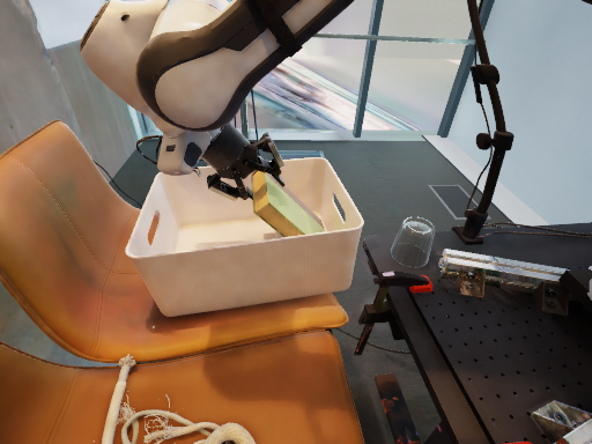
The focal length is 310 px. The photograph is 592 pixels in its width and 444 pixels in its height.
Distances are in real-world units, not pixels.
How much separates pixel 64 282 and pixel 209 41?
1.400ft

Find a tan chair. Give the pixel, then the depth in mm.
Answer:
[285,411], 450 mm

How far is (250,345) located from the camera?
20.23 inches

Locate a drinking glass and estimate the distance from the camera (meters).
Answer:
(412,235), 0.588 meters

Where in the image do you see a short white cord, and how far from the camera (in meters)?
(199, 426), 0.422 meters

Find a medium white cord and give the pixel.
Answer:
(133, 421)

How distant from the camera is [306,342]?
51.3cm

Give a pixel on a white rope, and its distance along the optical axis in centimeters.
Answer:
[113,413], 42.6 centimeters

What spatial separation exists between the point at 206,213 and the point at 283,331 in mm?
369

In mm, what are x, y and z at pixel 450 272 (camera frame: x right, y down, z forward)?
(287, 93, 577)

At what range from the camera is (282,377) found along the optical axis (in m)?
0.48

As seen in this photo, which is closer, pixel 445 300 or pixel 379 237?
pixel 445 300

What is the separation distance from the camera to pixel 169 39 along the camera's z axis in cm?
26.9

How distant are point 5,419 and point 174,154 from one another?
36.4cm

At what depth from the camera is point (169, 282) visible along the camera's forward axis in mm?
503

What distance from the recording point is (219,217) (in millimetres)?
774

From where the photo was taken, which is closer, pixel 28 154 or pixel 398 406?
pixel 28 154

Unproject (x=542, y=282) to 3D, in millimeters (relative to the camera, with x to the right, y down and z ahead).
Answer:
(429, 105, 540)

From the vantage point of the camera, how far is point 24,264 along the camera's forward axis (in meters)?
0.40

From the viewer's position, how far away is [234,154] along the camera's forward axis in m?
0.48

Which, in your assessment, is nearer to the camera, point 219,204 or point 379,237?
point 379,237

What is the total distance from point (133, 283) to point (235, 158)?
34.0 cm
